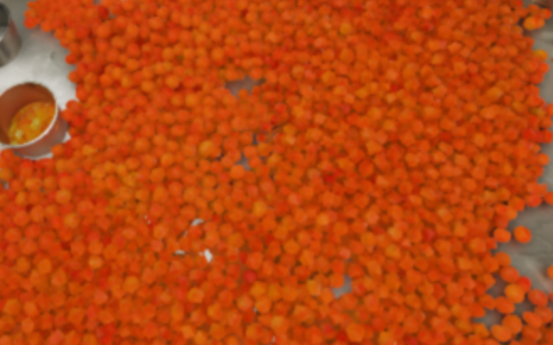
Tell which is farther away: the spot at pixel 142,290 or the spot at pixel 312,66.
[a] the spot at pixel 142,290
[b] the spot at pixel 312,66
b
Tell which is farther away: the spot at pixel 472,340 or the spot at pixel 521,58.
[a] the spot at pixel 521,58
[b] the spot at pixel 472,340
a
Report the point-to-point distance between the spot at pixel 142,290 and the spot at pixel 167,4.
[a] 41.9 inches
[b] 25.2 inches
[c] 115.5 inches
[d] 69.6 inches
b
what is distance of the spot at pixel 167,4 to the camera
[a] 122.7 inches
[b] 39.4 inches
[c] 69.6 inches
b
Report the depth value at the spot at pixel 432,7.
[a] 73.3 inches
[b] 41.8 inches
b
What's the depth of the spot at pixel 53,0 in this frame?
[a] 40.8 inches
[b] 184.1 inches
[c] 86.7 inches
a
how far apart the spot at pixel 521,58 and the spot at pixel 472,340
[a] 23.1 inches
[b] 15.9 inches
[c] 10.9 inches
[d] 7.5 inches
a
